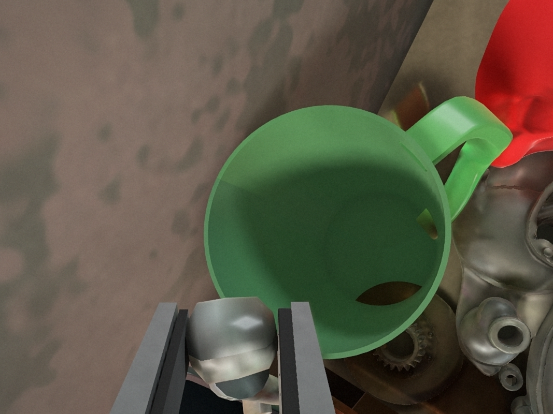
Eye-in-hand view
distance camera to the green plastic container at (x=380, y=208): 41 cm
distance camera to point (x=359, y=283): 41 cm
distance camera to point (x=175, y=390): 9 cm
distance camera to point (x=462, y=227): 36 cm
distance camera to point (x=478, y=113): 23 cm
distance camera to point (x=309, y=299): 34 cm
